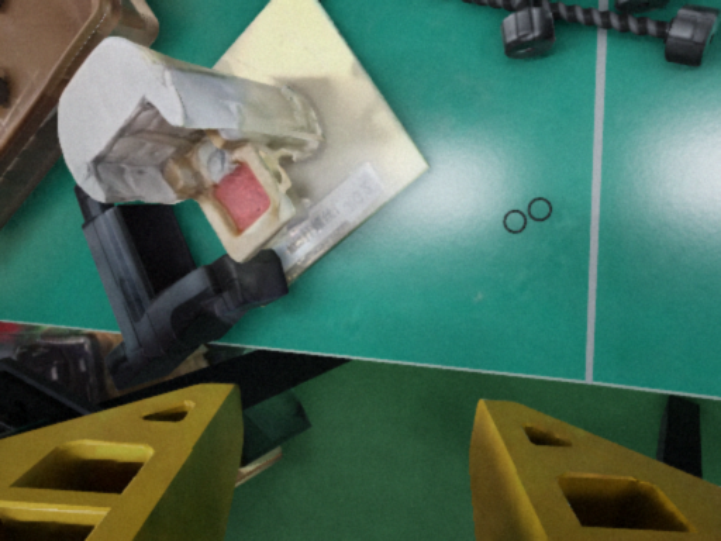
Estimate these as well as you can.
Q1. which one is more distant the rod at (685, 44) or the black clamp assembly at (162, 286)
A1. black clamp assembly

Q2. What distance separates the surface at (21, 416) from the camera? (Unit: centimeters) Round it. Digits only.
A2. 55

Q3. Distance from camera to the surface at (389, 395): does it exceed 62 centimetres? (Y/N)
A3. Y.

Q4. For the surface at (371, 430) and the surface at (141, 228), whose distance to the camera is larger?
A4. surface at (371, 430)

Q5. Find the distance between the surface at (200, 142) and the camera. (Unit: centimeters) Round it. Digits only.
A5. 35

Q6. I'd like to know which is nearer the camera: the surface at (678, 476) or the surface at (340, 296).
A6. surface at (678, 476)

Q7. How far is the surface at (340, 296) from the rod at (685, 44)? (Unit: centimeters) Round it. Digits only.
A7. 23

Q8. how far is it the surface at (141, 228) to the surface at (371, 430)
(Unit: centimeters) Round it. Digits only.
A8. 90

